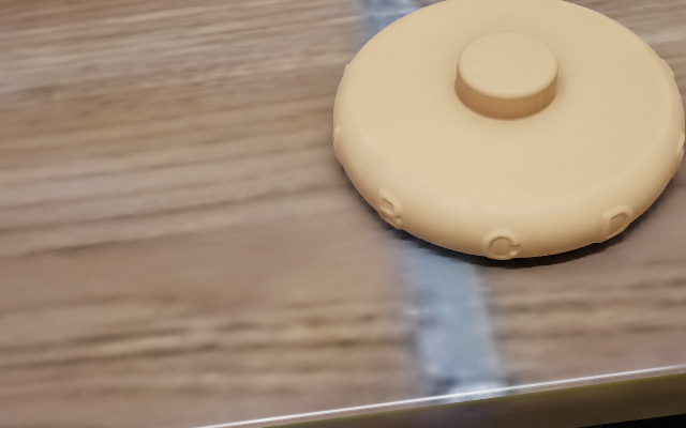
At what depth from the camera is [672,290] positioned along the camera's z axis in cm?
18.9

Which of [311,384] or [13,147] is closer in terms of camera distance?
[311,384]

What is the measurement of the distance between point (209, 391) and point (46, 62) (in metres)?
0.140

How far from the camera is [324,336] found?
0.189m

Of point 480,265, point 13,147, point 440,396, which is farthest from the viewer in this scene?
point 13,147

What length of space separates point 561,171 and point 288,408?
0.279 feet

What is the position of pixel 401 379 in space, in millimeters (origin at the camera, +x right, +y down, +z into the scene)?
(13, 38, 180)

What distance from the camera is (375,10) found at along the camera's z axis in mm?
267

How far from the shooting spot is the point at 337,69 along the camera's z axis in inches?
9.84

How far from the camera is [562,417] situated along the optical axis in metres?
0.188

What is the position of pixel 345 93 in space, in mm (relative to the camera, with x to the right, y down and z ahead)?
(1, -33, 218)

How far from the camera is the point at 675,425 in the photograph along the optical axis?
102.7cm

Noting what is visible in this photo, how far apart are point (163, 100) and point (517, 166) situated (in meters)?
0.115

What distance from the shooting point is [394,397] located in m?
0.178

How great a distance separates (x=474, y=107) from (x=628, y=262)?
54 millimetres

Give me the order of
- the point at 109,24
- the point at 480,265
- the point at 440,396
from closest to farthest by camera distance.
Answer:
the point at 440,396
the point at 480,265
the point at 109,24

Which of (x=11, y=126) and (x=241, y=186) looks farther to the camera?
(x=11, y=126)

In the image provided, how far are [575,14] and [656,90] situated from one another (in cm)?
3.7

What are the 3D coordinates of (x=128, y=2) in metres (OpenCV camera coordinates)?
(-0.076, -0.075, 0.282)

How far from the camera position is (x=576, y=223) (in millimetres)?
186

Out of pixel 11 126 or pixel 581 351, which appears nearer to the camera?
pixel 581 351

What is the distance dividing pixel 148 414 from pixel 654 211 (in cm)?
13.4

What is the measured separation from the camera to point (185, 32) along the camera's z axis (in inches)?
10.57
